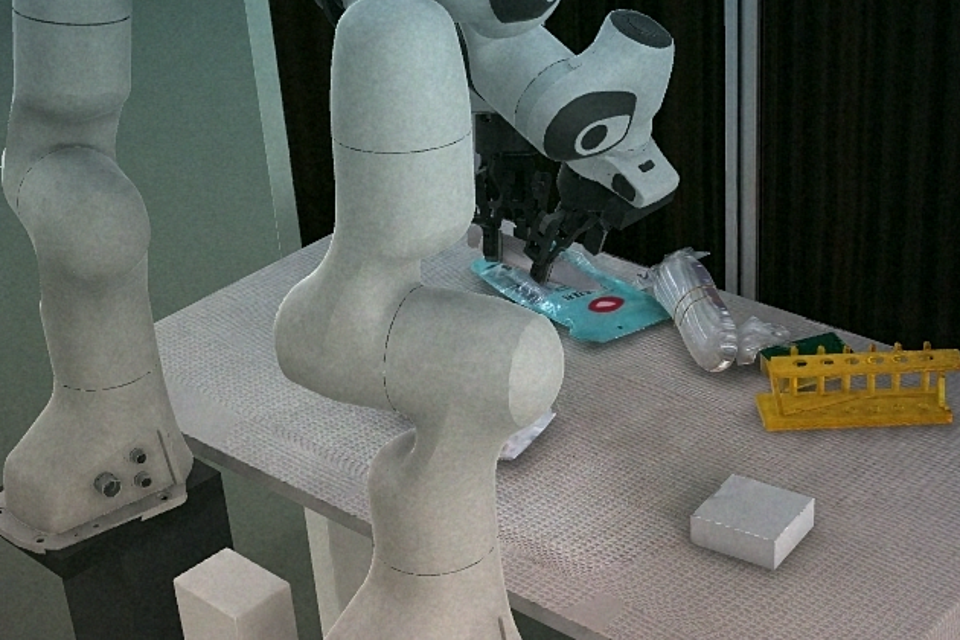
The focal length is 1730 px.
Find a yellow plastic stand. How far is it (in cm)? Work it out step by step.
Pixel: (799, 406)
Edge pixels: (772, 388), (944, 381)
Apparent size = √((944 - 772)² + (388 - 381)²) = 172 px
True size ≈ 19.3 cm
Depth = focal length × true size / apparent size = 1730 × 19.3 / 172 = 194.1 cm
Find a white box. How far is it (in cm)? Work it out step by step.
Pixel: (755, 508)
Edge pixels: (702, 504), (802, 536)
Apparent size = √((802 - 702)² + (536 - 504)²) = 105 px
True size ≈ 10.7 cm
Depth = focal length × true size / apparent size = 1730 × 10.7 / 105 = 176.3 cm
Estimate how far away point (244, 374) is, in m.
2.127
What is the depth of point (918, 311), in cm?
227.1
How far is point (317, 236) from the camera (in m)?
2.746
